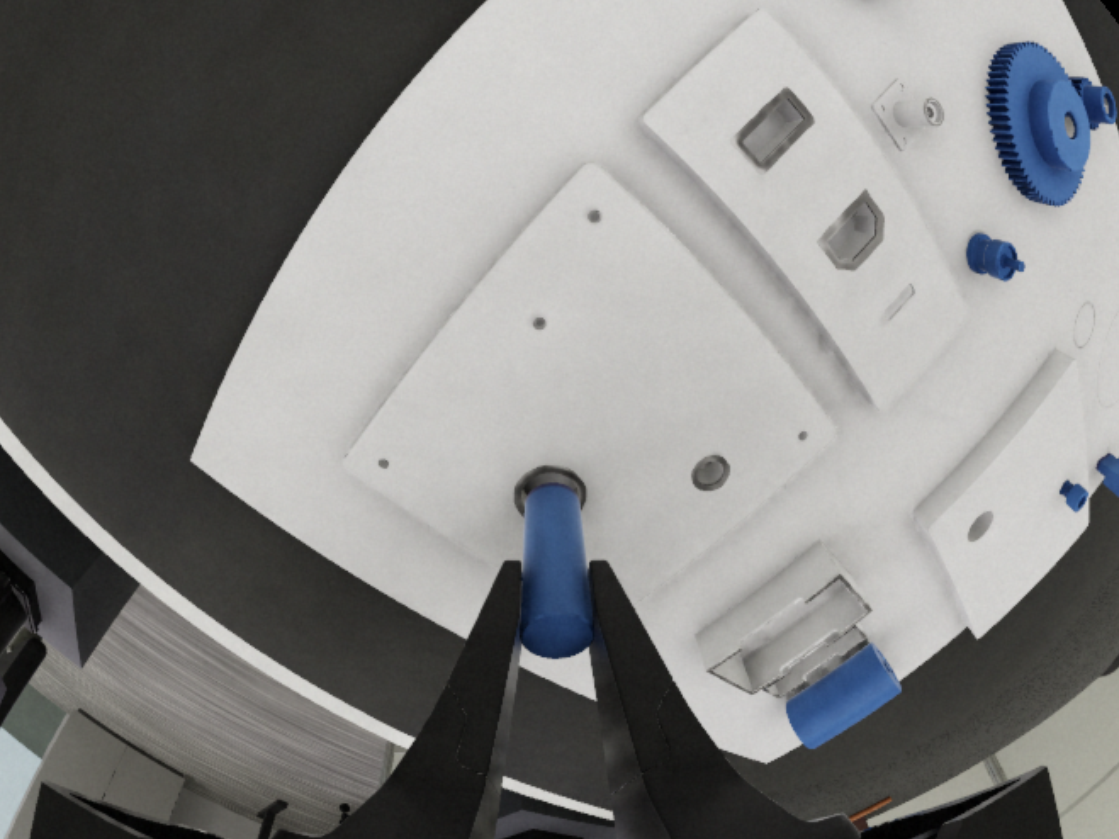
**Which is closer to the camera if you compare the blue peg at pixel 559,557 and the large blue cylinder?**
The blue peg.

